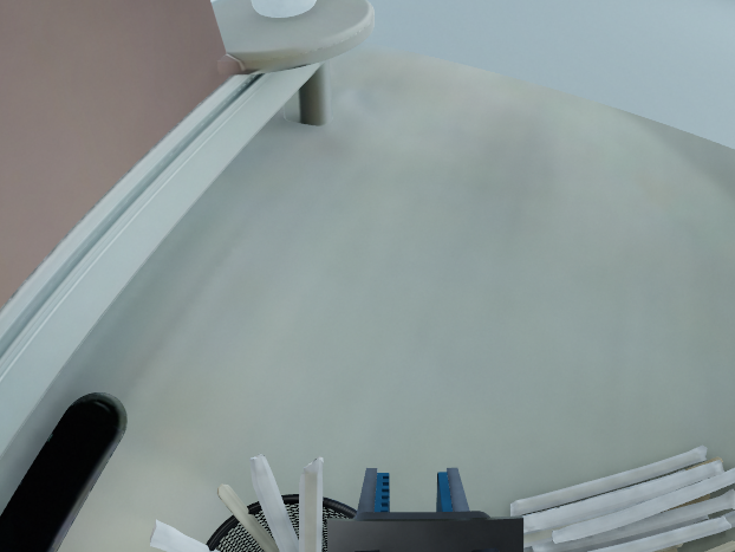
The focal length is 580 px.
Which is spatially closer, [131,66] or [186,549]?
[186,549]

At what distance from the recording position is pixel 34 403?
1.003 feet

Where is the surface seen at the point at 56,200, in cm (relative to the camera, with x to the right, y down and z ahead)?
(-18.7, -4.4, 31.3)

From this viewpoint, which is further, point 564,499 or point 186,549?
point 564,499

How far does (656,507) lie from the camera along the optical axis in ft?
1.04

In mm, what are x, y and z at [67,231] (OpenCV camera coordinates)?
(-187, -27, 330)

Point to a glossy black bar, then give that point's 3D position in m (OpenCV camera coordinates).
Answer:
(96, 432), at (-0.195, 0.112, 0.377)

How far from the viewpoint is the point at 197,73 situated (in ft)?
1.36

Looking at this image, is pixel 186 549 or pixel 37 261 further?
pixel 37 261

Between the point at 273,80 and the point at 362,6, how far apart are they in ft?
0.37

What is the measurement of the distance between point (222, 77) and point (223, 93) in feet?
0.07

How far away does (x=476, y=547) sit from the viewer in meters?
0.07

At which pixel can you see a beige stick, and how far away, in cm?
(270,549), 24.8 cm

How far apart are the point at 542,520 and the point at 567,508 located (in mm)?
18

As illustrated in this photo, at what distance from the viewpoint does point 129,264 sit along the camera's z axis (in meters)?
0.37

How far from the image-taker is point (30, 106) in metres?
0.27

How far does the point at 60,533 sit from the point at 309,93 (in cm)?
48.8

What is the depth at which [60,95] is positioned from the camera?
0.963 feet

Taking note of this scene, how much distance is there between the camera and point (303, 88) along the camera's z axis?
0.61m
